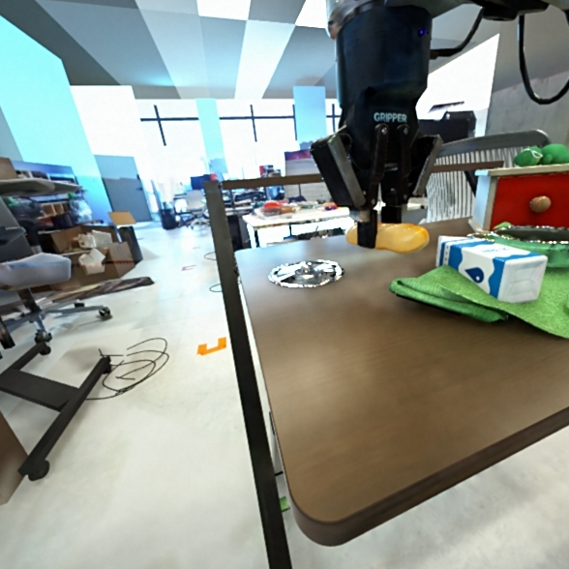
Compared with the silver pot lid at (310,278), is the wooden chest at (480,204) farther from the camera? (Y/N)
Y.
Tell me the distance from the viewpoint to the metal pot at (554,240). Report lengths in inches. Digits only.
11.3
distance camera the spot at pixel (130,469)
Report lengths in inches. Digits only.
35.0
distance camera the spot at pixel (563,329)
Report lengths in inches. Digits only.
6.3
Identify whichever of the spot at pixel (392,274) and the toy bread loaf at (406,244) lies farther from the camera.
spot at pixel (392,274)
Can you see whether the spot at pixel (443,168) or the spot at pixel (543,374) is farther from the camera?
spot at pixel (443,168)
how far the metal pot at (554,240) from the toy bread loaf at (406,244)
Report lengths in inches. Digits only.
10.2
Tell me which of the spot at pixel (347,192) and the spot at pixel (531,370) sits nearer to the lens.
spot at pixel (531,370)
